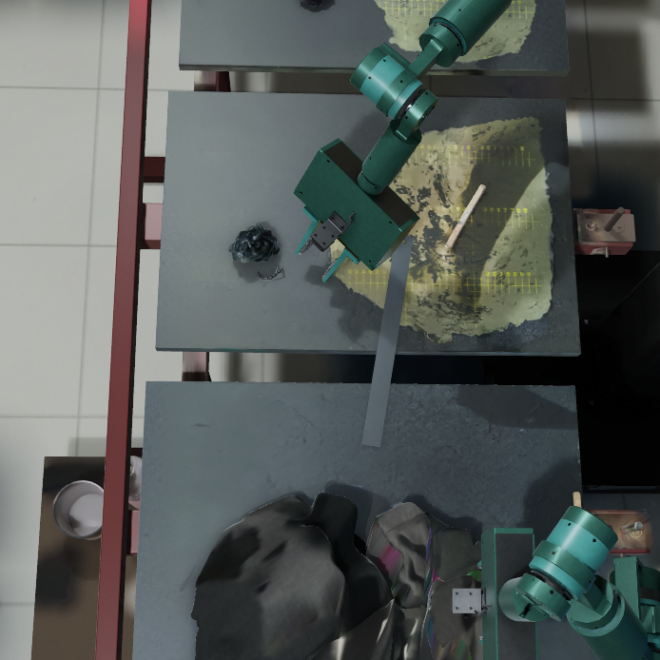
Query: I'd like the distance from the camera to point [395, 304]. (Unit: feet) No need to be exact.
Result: Its depth is about 5 feet.
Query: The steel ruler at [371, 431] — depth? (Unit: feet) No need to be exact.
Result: Around 5 feet.
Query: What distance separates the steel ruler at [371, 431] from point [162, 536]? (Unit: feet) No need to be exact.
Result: Somewhere around 1 foot.
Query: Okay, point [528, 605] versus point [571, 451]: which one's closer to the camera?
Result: Going with point [528, 605].
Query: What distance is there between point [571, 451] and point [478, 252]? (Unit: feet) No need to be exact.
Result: approx 1 foot
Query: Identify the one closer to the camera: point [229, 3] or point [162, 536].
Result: Point [162, 536] is nearer.
